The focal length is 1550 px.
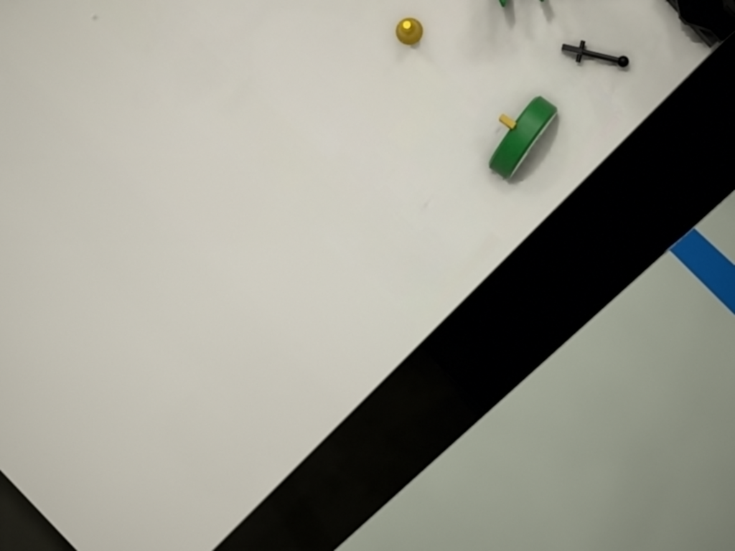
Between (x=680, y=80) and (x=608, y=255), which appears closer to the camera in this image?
(x=680, y=80)

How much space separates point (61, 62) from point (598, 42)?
54.7 centimetres

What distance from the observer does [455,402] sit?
89.72 inches

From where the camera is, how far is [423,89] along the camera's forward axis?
155.5 centimetres

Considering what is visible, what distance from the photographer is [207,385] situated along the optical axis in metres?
1.570

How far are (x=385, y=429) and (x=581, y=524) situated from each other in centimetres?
78.1

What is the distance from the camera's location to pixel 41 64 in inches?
62.77

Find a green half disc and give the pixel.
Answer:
(539, 116)

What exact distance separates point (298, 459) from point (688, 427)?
38.8 centimetres

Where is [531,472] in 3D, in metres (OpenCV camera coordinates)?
(0.163, 0.196, 1.536)

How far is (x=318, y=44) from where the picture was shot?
156.7 cm

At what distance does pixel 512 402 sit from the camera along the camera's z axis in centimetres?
153.9

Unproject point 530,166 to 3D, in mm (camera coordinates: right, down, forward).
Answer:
(163, -108, 1543)

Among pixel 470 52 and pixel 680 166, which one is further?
pixel 680 166

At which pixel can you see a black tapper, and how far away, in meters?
(619, 61), 1.526 meters

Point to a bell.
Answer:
(405, 33)

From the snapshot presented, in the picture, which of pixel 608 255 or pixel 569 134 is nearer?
pixel 569 134

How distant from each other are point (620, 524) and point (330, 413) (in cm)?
30.7

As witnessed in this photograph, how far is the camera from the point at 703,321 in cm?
152.3

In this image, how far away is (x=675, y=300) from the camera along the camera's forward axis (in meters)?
1.526
